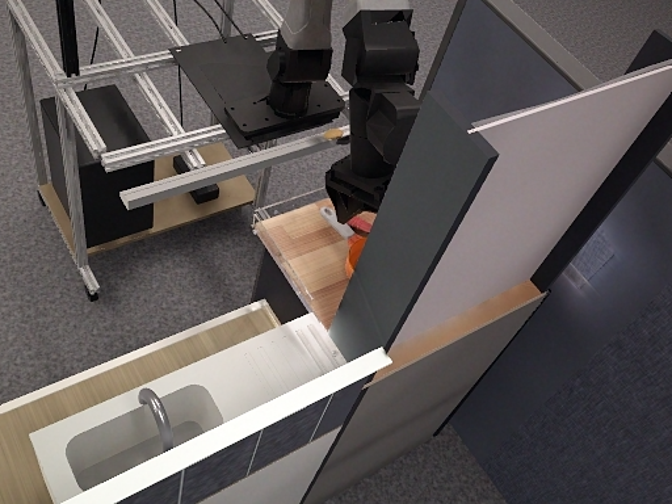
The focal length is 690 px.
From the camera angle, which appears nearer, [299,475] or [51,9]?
[299,475]

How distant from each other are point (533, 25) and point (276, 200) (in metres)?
0.941

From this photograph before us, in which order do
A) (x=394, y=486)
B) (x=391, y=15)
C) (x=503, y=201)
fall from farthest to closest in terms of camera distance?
(x=394, y=486) > (x=391, y=15) > (x=503, y=201)

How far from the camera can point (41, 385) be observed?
4.581ft

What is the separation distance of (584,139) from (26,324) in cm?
121.5

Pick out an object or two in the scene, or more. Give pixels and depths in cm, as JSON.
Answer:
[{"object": "wood-grain panel", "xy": [91, 372], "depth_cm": 92.9}]

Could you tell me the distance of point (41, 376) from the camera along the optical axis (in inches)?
55.43

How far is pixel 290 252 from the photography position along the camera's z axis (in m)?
0.977

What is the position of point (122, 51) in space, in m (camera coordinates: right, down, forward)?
(-0.368, -0.346, 1.188)

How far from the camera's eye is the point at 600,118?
70.7cm

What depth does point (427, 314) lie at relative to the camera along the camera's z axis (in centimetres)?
89.3

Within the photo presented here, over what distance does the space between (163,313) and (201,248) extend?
0.673 ft

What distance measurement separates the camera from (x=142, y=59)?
116.4 centimetres

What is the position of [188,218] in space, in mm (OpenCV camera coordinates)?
(-349, -79, 1624)

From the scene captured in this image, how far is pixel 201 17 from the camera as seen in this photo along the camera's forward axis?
2.246 metres

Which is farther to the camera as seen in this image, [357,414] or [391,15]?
[357,414]

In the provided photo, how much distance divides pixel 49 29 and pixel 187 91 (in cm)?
46.0

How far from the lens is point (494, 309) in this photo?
3.268 ft
